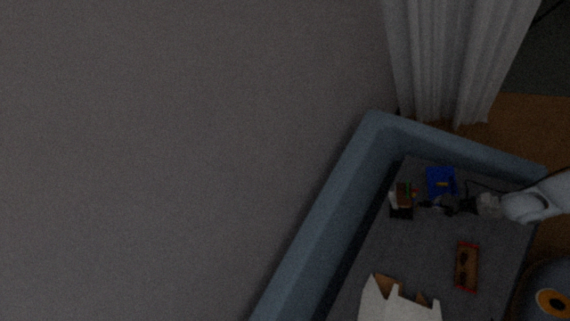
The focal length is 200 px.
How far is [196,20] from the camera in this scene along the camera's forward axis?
0.491 metres

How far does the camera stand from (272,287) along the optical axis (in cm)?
94.0

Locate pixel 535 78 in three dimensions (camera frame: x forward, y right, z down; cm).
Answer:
(142.5, 177.3, -58.3)

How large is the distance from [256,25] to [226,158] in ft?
1.379

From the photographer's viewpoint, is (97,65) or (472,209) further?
(472,209)

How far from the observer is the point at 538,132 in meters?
1.299

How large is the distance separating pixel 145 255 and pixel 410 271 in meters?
1.026

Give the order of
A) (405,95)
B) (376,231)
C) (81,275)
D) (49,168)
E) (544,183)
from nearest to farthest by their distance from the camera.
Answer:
(49,168)
(81,275)
(544,183)
(376,231)
(405,95)

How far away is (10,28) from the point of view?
12.52 inches

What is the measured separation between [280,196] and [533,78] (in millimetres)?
1987

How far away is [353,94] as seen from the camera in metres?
1.137

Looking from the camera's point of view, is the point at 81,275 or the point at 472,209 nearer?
the point at 81,275

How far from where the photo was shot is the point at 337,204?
971 millimetres

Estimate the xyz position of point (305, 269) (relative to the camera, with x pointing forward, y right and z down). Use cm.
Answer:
(94.3, 9.4, 51.1)

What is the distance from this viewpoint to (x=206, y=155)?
62.6 cm

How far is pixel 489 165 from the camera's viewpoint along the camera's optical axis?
89.3cm

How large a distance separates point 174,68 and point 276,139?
430 mm
